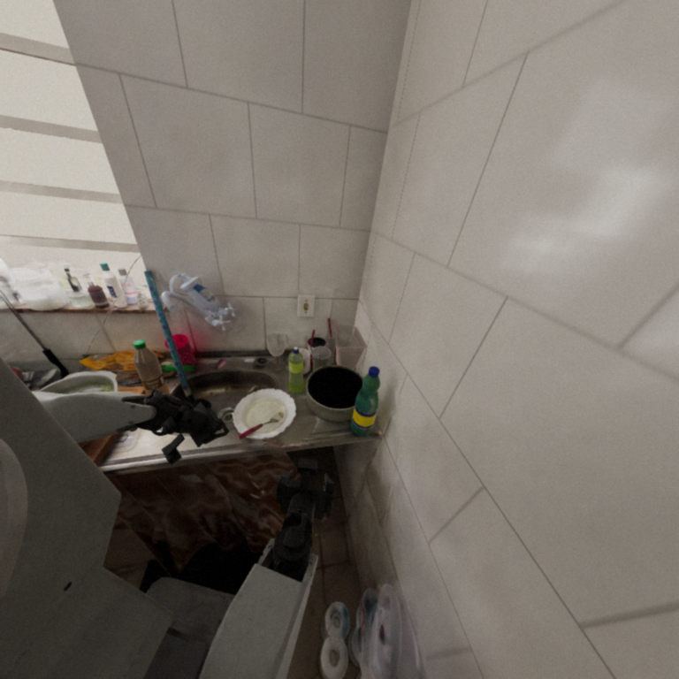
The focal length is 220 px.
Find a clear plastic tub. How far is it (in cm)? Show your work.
Position in the image: (354, 348)
Edge pixels: (336, 347), (366, 347)
Span in pixels = 366 − 336 = 30 px
Real span ≈ 13.7 cm
Depth = focal length × real span ÷ span in pixels = 220 × 13.7 ÷ 30 = 100.5 cm
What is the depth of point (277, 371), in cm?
107.9
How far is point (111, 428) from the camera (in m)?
0.428
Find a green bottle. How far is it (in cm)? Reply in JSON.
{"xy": [360, 424], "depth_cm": 80.8}
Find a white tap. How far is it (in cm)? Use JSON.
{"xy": [209, 306], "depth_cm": 87.2}
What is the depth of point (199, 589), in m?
0.903
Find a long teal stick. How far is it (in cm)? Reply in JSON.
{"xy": [186, 387], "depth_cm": 88.3}
